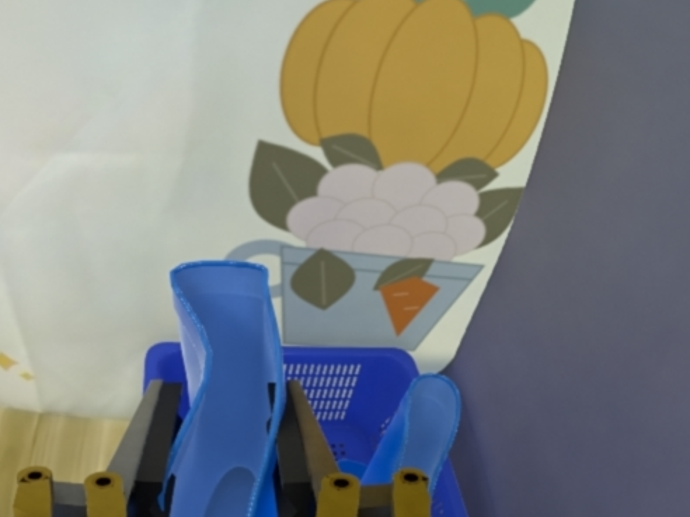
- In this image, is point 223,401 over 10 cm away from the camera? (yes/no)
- yes
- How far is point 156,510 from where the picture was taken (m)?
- 0.135 m
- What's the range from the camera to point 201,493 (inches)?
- 11.3 in
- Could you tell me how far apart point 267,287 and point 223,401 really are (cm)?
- 9.7 cm
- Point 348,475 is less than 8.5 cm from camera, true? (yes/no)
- no
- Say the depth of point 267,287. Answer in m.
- 0.202 m
